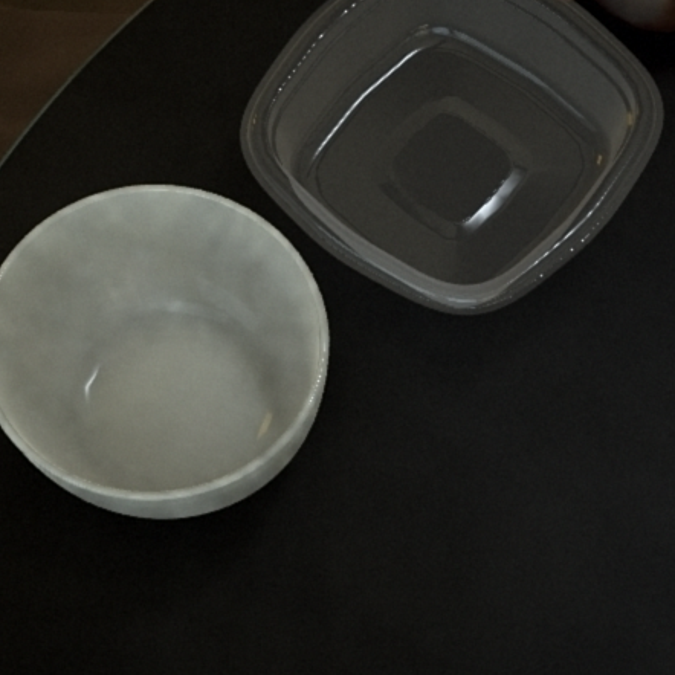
Guess how far the white bowl located at (116, 330) is from the lens. 5.7 feet
distance from camera to the surface at (370, 420)? 5.7 feet
Work out how far the surface at (497, 665) is from the camera's viewpoint. 5.5 feet
So how far away from us is the empty clear lunch box located at (527, 125) in this picture? 5.9 feet
Can you tell how far the surface at (397, 599) is from the camera? 5.5 feet
I'd like the distance from the camera to the surface at (104, 77). 5.9 feet
Depth reading at the surface at (257, 332)? 5.7 feet
Guess how far the surface at (542, 324) is from the lens. 5.7 feet
